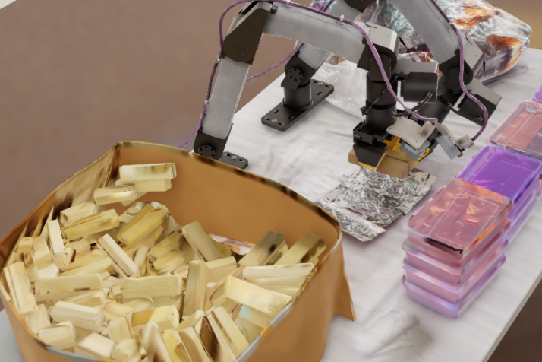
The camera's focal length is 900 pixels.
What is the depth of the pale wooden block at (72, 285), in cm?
153.7
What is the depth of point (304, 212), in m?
1.554
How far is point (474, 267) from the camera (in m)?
1.513
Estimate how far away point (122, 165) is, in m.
1.781
